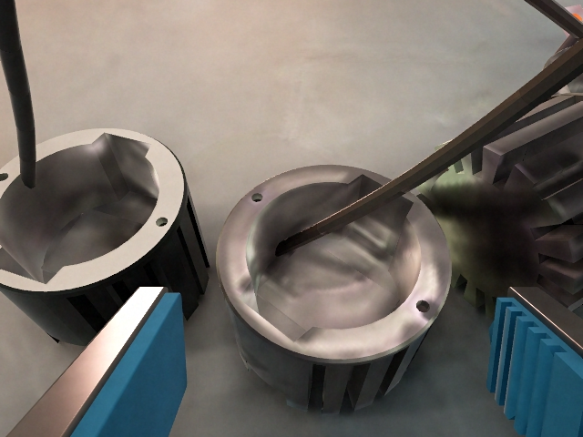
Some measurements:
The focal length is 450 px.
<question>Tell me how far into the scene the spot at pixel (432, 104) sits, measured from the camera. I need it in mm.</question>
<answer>184</answer>
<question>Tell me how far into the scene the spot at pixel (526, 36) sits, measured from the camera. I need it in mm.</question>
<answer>213</answer>
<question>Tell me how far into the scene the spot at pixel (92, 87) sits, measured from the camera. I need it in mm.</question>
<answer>194</answer>
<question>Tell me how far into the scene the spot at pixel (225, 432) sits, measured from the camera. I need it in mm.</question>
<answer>110</answer>
